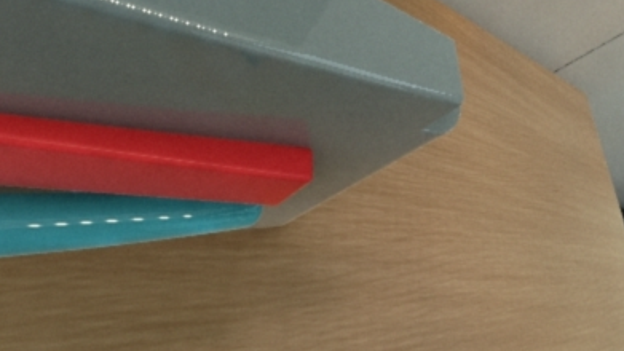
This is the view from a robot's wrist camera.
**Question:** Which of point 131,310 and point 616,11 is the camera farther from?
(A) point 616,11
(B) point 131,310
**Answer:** A

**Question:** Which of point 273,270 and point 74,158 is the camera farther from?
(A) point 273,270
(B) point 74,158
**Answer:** A

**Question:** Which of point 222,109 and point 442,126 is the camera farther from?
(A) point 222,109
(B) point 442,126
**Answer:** B

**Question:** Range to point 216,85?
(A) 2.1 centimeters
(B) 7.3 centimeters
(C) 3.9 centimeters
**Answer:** B

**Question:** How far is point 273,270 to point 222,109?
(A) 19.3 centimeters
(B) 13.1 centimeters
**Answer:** A

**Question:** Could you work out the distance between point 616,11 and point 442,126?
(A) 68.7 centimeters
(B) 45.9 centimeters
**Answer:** A

